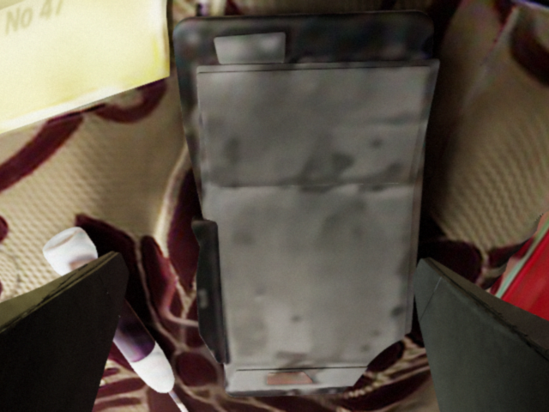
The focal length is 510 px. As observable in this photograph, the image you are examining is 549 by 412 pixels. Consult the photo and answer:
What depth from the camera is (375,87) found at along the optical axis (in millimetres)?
143

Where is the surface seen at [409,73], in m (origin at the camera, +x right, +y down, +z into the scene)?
(0.037, -0.037, 0.141)

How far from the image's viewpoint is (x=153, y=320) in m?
0.196

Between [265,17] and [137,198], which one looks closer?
[265,17]

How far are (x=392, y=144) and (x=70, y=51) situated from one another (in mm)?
94

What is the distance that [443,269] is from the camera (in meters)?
0.132

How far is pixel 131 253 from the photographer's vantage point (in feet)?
0.598

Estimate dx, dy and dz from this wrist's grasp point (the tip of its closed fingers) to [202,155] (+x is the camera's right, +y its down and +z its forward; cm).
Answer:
(-2.0, -2.8, 0.7)

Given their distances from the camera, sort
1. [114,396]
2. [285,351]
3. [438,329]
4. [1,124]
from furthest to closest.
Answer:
1. [114,396]
2. [285,351]
3. [1,124]
4. [438,329]

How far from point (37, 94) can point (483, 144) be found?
5.26 inches

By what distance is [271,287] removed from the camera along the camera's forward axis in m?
0.178

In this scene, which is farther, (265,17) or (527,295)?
(527,295)

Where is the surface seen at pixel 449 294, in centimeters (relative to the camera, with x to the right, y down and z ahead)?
(4.2, 2.1, 12.2)

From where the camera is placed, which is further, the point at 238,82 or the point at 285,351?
the point at 285,351

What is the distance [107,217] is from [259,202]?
53 millimetres

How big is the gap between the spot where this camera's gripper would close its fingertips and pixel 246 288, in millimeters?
37

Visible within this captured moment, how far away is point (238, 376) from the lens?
19.8 centimetres

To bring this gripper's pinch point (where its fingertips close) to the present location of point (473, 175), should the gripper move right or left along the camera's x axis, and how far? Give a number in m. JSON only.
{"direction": "right", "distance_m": 0.065}

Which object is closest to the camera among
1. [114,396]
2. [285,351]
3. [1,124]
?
[1,124]

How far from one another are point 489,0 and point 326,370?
138 millimetres

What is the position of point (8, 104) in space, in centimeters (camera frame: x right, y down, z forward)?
(-7.6, -2.9, 14.7)

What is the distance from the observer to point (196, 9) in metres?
0.141

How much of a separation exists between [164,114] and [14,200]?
0.061m

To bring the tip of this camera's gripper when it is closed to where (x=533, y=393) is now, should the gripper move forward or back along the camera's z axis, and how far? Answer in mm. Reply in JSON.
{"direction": "back", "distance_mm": 61}

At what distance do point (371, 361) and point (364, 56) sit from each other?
0.378 ft

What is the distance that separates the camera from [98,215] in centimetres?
17.2

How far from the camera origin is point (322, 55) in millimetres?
139
